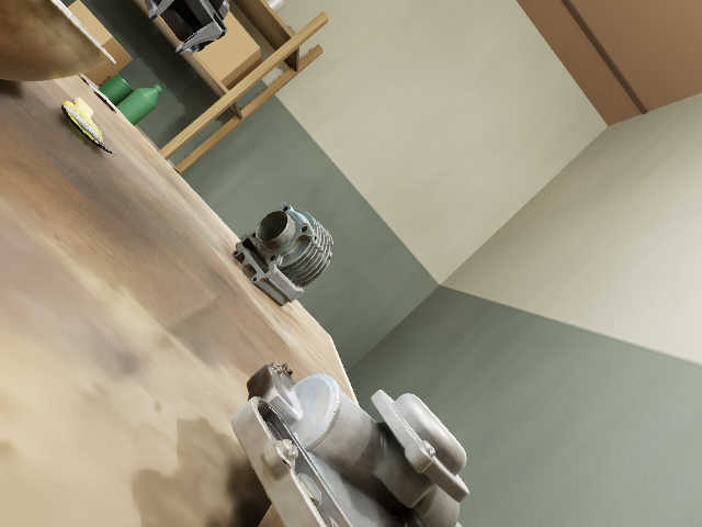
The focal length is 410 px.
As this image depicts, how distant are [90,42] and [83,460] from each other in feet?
0.911

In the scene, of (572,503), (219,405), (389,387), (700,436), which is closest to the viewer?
(219,405)

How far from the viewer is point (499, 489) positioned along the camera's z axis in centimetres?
101.1

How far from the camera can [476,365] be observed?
151.3 cm

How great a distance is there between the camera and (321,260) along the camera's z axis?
618mm

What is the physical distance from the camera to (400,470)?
0.524 feet

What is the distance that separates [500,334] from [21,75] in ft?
5.134

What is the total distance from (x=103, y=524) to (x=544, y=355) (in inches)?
54.43

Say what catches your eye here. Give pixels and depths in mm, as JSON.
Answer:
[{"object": "silver cylinder block", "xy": [282, 240], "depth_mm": 580}, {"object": "yellow paint brush", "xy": [80, 121], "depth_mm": 386}]

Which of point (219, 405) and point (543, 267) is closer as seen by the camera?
point (219, 405)

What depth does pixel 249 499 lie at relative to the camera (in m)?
0.164

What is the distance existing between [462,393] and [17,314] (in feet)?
4.807

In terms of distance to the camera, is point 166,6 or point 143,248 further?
point 166,6

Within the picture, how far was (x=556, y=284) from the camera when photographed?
1556mm

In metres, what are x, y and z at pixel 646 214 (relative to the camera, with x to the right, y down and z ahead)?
(1.093, -0.180, 1.500)

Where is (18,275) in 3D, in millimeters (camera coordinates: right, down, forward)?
(-123, 4, 150)

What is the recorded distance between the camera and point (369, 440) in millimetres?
160

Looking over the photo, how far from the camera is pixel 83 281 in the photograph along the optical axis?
18.7 cm
